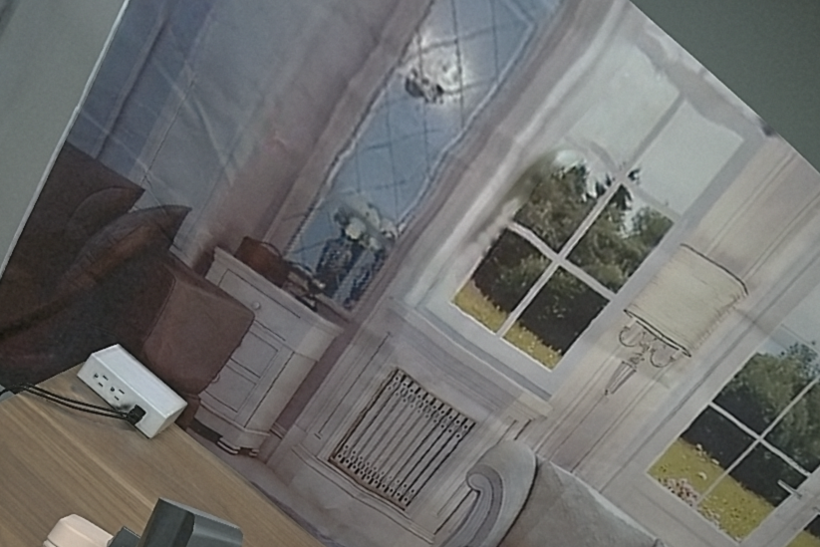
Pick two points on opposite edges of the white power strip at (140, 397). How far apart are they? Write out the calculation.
True size ~ 14.9 cm
Opposite edges: (91, 354), (171, 424)
Size in the image = sqrt((171 - 91)**2 + (424 - 354)**2) = 106 px
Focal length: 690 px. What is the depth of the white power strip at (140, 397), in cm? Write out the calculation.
Distance from the camera = focal length * true size / size in the image = 690 * 14.9 / 106 = 97.0 cm
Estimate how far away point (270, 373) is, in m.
1.007
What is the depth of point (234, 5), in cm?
87.6
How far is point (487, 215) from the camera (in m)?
0.890
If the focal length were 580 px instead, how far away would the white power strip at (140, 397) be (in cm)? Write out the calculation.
Distance from the camera = focal length * true size / size in the image = 580 * 14.9 / 106 = 81.5 cm
